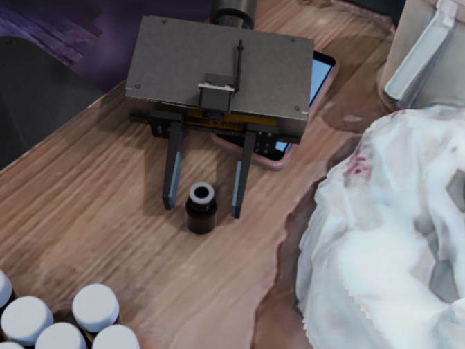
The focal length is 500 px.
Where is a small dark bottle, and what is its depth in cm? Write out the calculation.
Location: (201, 204)
Endpoints: (185, 208), (217, 208)
Apparent size = 217 − 185 = 32 px
Actual size ≈ 2.4 cm
Depth = focal length × actual size / apparent size = 500 × 2.4 / 32 = 37.5 cm
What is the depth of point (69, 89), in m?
0.908
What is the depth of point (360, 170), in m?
0.415
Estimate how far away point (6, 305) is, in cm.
32.8
